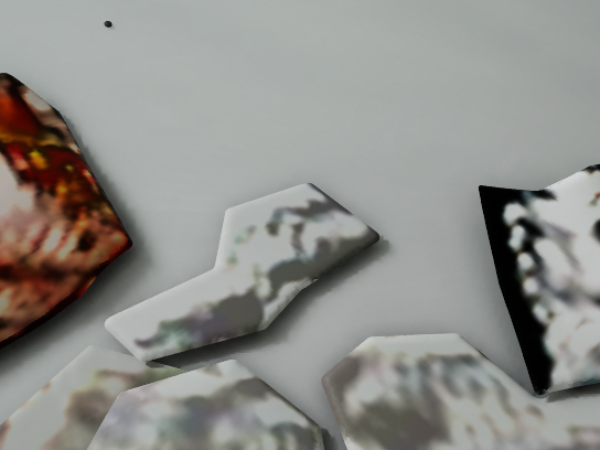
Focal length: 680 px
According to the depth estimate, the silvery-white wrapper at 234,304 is 309 mm from the camera.
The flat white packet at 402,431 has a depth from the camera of 268 mm.
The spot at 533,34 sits 433 mm from the camera.
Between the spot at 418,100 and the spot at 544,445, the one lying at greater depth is the spot at 418,100.
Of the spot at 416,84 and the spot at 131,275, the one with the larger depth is the spot at 416,84.
